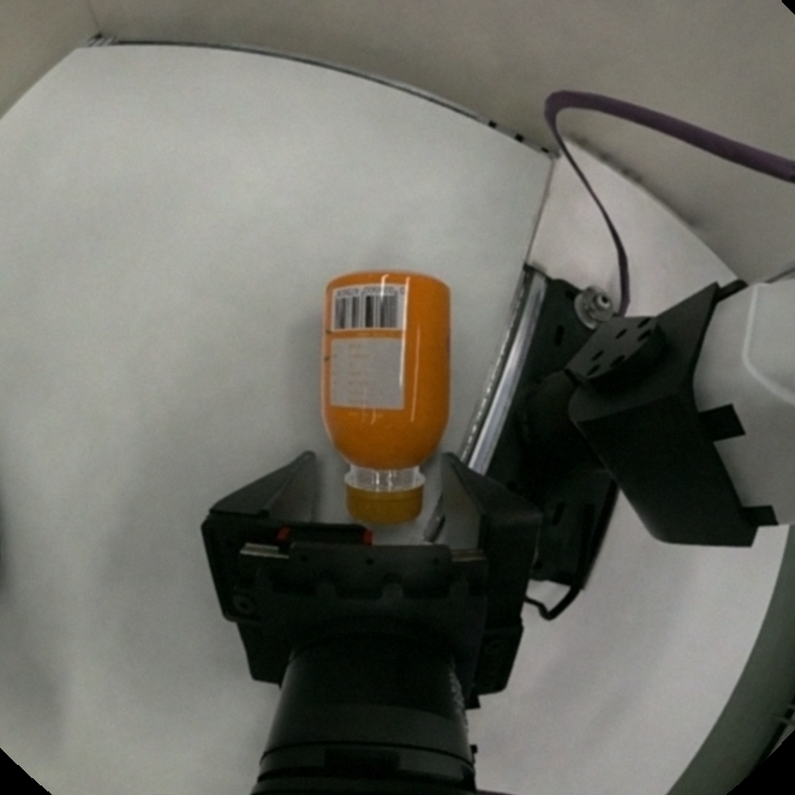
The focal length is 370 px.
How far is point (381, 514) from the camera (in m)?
0.166
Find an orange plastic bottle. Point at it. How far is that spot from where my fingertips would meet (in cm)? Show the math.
Where the fingertips would meet: pixel (378, 476), depth ≈ 19.8 cm
Orange plastic bottle: pixel (381, 368), depth ≈ 15.5 cm
Ahead = object depth - fingertip depth = 15.5 - 19.8 = -4.3 cm
Right of the fingertips ≈ 0.2 cm
Down from the fingertips ≈ -5.9 cm
Total distance = √(ahead² + right² + down²) = √((-4.3)² + 0.2² + (-5.9)²) = 7.3 cm
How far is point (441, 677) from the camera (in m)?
0.079
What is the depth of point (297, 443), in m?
0.206
